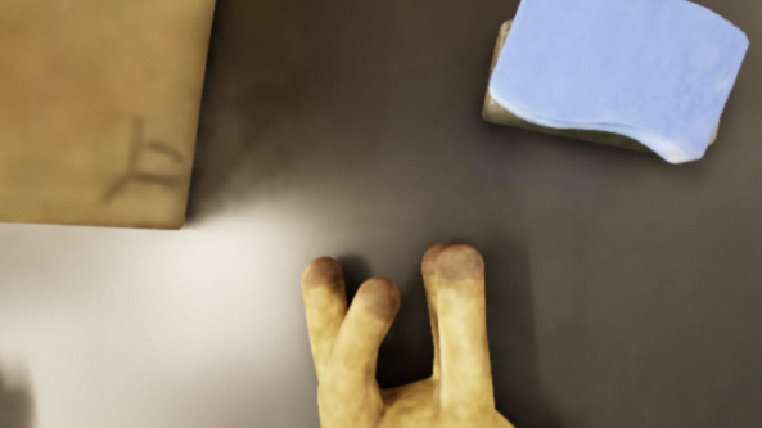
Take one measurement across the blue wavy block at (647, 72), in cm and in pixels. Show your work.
Actual size ~ 11.1 cm
Edge pixels: (509, 32), (728, 96)
Apparent size = sqrt((728 - 509)**2 + (96 - 32)**2) = 228 px
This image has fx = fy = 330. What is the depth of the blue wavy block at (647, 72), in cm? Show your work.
Depth = focal length * actual size / apparent size = 330 * 11.1 / 228 = 16.1 cm
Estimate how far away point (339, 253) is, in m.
0.206
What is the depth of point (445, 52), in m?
0.208
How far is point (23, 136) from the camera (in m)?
0.120
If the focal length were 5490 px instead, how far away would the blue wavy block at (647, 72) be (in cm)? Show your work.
Depth = focal length * actual size / apparent size = 5490 * 11.1 / 228 = 267.3 cm
